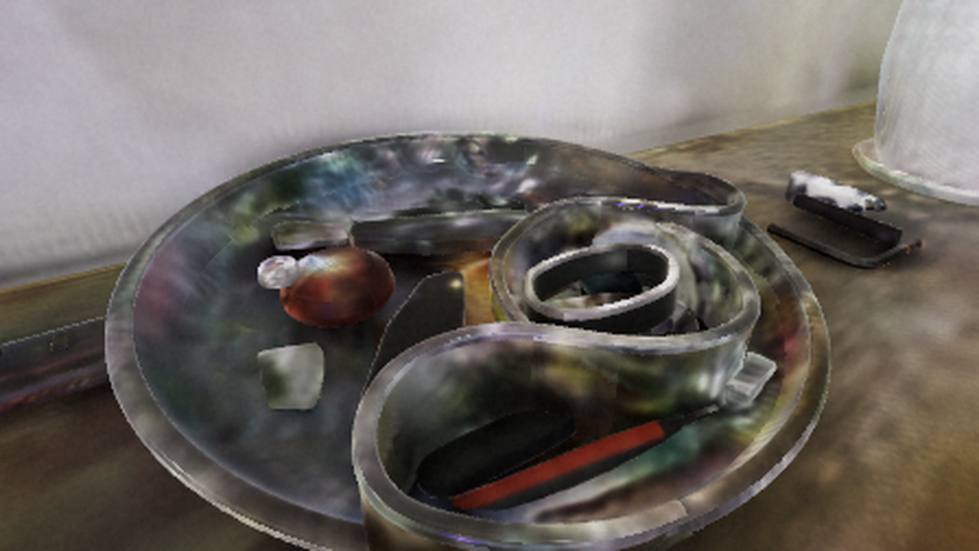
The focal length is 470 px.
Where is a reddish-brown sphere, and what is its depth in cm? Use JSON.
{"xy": [337, 272], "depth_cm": 19.1}
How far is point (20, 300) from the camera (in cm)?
22.7
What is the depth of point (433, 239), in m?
0.254
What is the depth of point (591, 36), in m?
0.392
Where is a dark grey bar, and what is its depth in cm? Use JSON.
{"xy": [446, 469], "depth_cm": 12.8}
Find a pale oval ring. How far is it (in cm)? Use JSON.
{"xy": [639, 320], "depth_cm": 18.0}
